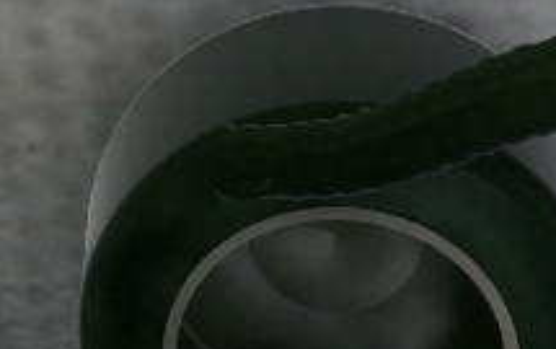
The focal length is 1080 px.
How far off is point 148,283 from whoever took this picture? Depth: 17.4 centimeters.
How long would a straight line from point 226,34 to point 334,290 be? 6.3 centimeters or so.
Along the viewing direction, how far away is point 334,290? Point 334,290 sits about 22.9 centimeters away.
